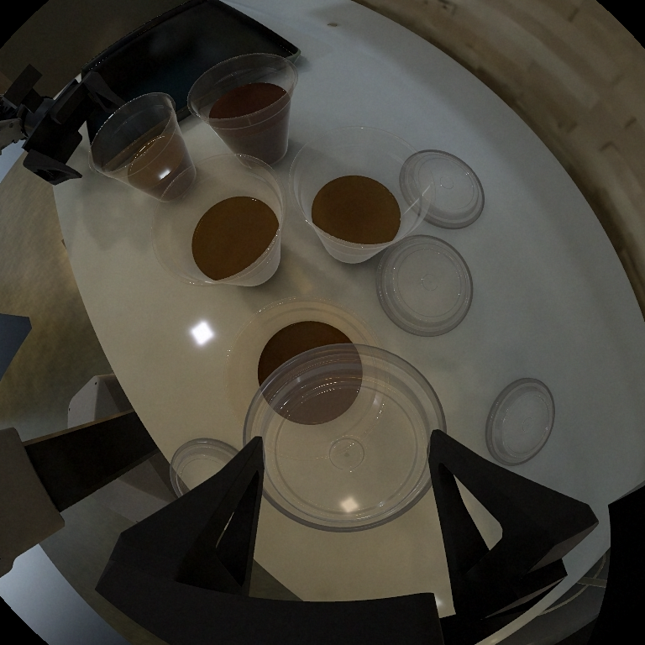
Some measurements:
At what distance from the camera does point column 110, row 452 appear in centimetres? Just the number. 42.2
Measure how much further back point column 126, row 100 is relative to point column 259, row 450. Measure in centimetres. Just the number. 16.7
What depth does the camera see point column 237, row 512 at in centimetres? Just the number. 9.2
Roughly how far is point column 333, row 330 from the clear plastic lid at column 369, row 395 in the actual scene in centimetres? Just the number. 8.4
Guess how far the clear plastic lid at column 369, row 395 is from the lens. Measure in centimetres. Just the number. 11.6
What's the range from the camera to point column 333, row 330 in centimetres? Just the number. 19.5
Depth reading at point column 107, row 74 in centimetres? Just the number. 28.7
